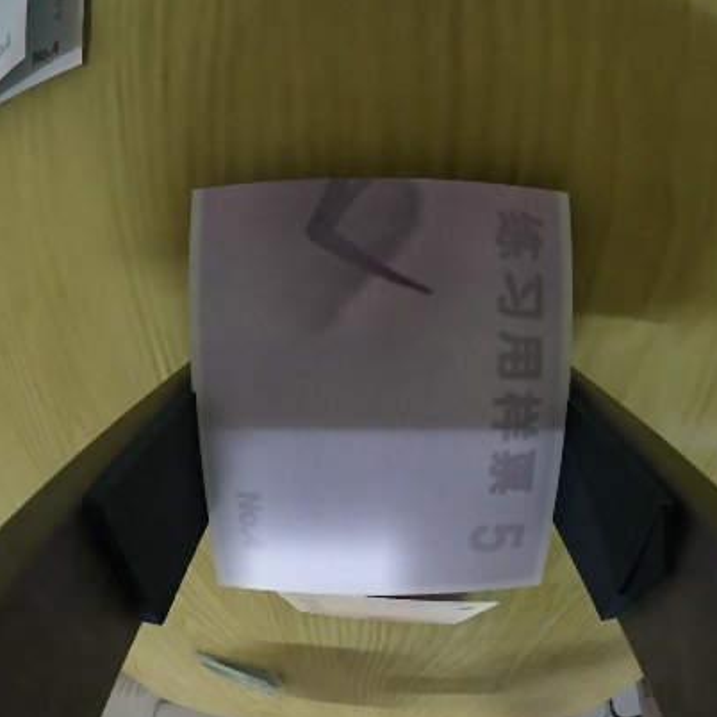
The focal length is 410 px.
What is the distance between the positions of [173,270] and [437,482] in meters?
0.080

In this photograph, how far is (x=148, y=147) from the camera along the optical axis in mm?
81

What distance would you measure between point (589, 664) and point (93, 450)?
0.318m

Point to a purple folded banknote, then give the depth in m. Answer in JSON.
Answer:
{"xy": [377, 461], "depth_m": 0.060}

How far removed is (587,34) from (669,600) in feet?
0.323

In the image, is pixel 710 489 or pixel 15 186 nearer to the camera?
pixel 710 489

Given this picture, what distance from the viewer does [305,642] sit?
199 millimetres

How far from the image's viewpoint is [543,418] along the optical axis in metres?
0.058

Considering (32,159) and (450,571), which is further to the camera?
(32,159)

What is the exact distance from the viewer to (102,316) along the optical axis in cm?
10.5

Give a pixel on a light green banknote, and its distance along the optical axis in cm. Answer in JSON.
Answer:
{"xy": [59, 45], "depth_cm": 6.4}

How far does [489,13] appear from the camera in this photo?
6.0cm

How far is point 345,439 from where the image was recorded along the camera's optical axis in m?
0.060

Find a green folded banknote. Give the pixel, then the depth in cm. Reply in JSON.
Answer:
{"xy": [259, 675], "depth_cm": 24.6}

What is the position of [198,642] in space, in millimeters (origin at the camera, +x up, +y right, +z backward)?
(-202, -117, -232)

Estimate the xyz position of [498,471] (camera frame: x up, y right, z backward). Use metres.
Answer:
(-0.017, 0.022, -0.059)

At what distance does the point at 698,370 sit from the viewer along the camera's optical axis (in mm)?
90

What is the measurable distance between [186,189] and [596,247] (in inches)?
3.72

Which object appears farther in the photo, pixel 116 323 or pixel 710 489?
pixel 116 323

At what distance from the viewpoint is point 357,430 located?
2.35 inches
